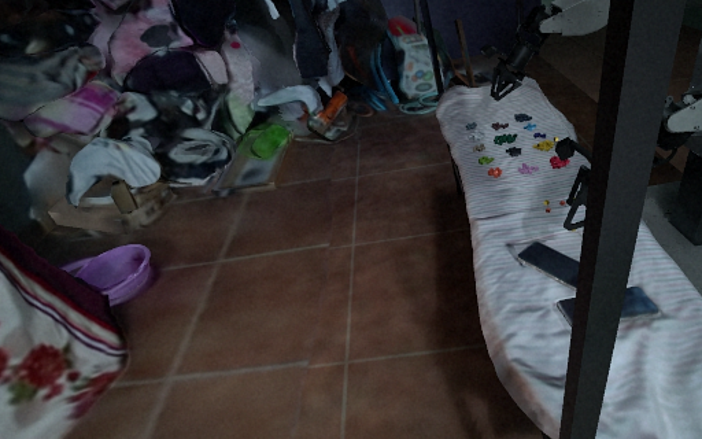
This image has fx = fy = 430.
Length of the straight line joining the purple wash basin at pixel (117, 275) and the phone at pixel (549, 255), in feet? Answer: 6.1
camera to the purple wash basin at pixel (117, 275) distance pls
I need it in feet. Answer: 6.7
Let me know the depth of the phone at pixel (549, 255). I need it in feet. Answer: 2.9
